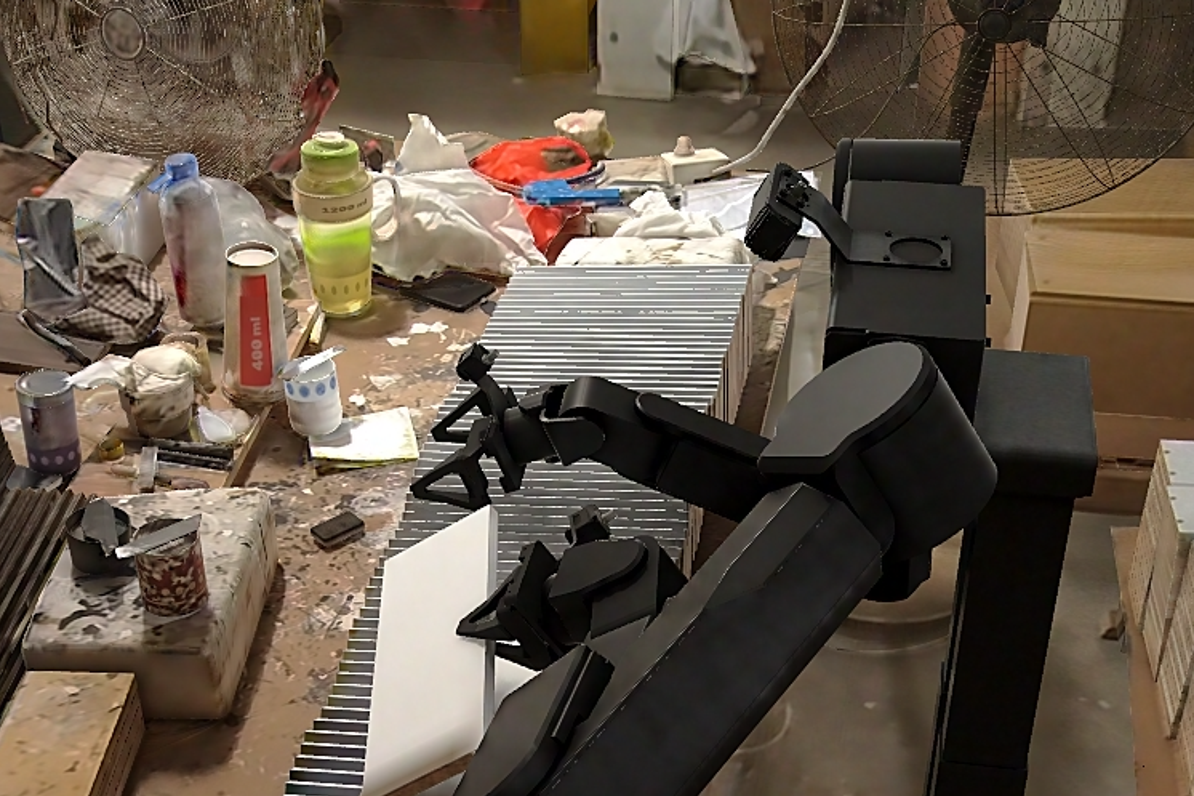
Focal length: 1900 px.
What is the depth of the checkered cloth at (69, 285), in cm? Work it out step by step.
Real size ≈ 15.1 cm
Edges: (32, 331), (105, 243)
Apparent size = √((105 - 32)² + (331 - 243)²) = 114 px
Depth = focal length · real size / apparent size = 1900 · 15.1 / 114 = 251.7 cm
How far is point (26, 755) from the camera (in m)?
1.74
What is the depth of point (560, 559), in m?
1.50
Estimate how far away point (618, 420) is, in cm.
180.8
